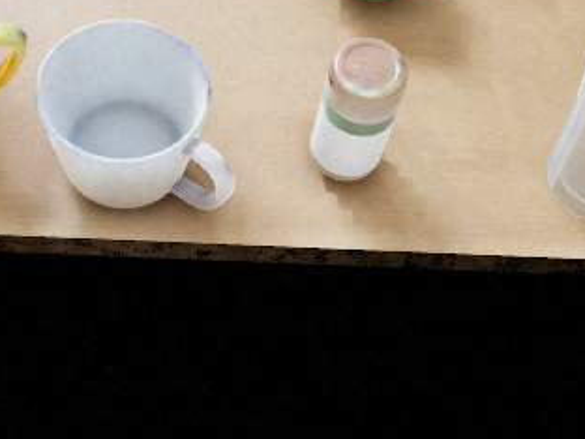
When point (512, 145) and point (117, 432) are compared by distance to the camera, the closer is point (512, 145).
Of point (347, 398) and the spice jar at (359, 104), the one nearer the lens is the spice jar at (359, 104).
Measured from the camera, the white mug at (120, 100) is 31.1 in away.
Checking point (299, 254) against point (456, 372), the one with less depth is point (299, 254).
The z-distance from the camera to point (308, 241) is 30.3 in.
From the viewpoint of this photo, point (289, 75) is 32.6 in away.
